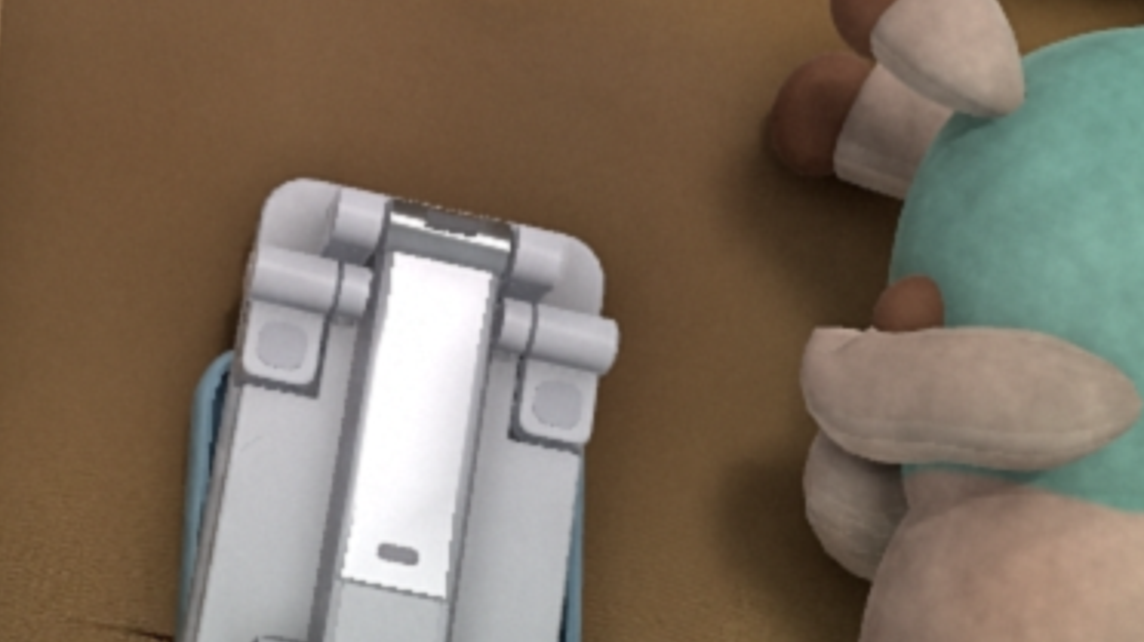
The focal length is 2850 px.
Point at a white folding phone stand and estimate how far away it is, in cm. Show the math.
Location: (370, 471)
Edge pixels: (221, 411), (580, 474)
Span in pixels = sqrt((580 - 221)^2 + (474 - 411)^2) = 364 px
Actual span ≈ 6.6 cm
Depth = focal length * actual span / span in pixels = 2850 * 6.6 / 364 = 51.7 cm
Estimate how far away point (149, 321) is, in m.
0.538
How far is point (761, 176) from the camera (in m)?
0.572
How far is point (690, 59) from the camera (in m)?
0.580
